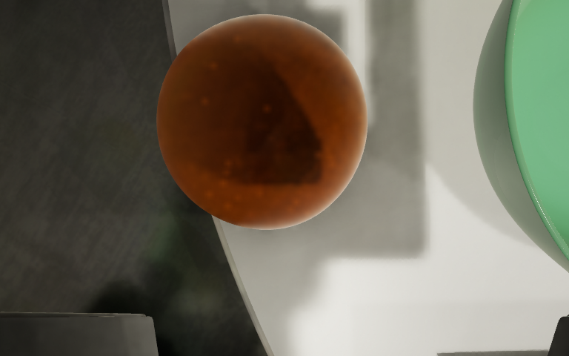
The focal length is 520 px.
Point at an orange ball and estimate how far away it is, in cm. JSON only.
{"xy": [280, 116], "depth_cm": 14.2}
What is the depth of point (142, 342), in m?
0.09
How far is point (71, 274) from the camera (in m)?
0.93
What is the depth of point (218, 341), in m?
0.94
